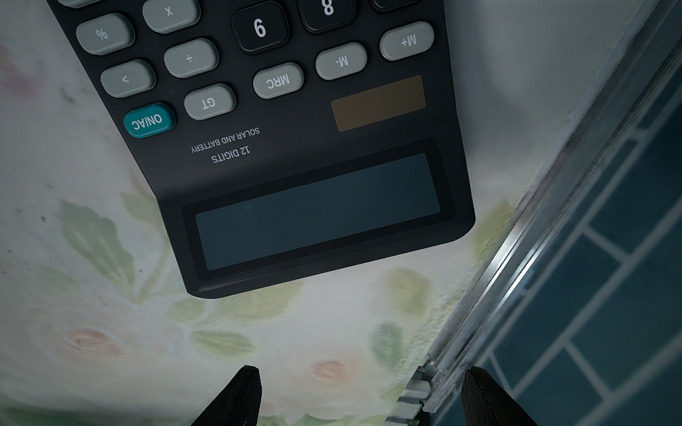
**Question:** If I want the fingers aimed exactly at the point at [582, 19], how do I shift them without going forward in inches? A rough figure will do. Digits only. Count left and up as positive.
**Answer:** -3, 4

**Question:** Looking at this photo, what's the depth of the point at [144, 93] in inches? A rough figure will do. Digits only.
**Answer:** 4

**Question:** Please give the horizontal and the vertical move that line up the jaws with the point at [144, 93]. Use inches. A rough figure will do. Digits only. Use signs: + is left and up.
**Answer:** 3, 3

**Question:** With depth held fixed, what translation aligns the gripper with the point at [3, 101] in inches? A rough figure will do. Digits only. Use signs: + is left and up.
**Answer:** 6, 3

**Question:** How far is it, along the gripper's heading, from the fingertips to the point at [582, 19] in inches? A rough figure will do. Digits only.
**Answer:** 3

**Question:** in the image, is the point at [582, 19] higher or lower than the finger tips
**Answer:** higher

